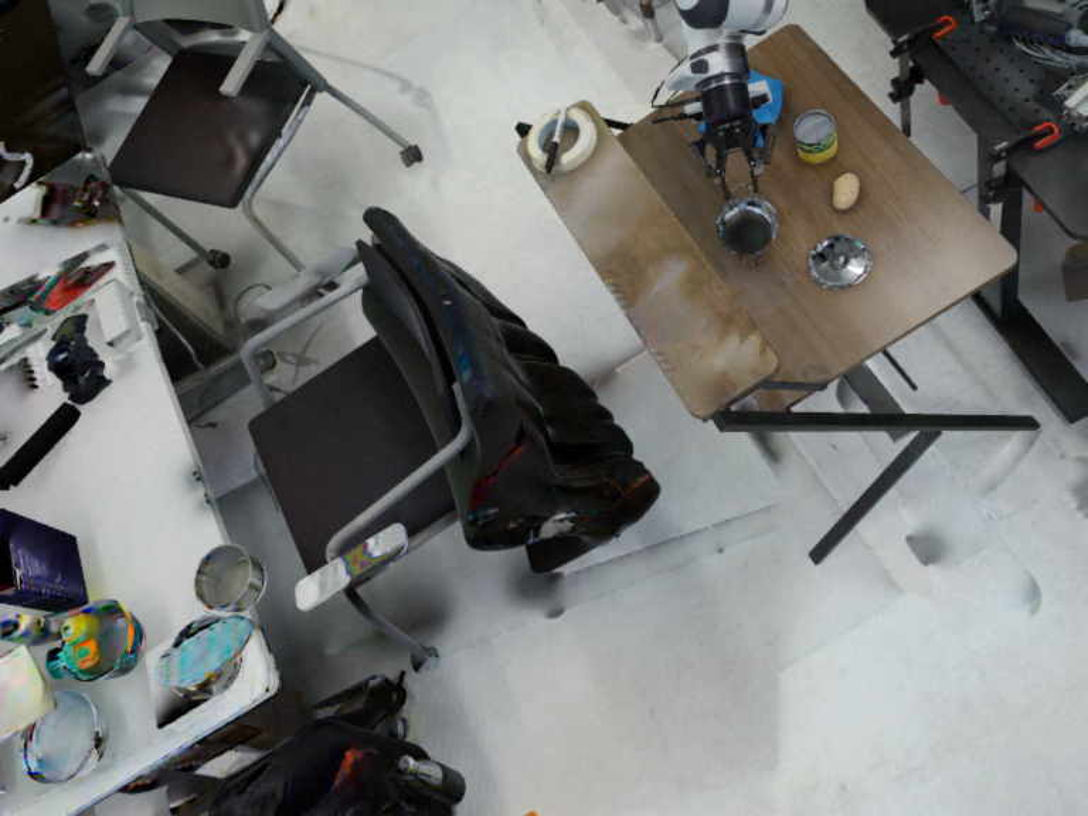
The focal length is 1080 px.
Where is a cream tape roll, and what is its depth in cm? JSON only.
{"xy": [580, 146], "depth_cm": 177.0}
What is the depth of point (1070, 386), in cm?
215.8
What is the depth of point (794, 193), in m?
1.779
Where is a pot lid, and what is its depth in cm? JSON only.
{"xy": [825, 264], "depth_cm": 170.5}
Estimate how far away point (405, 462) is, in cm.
208.3
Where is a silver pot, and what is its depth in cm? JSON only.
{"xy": [750, 216], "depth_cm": 166.9}
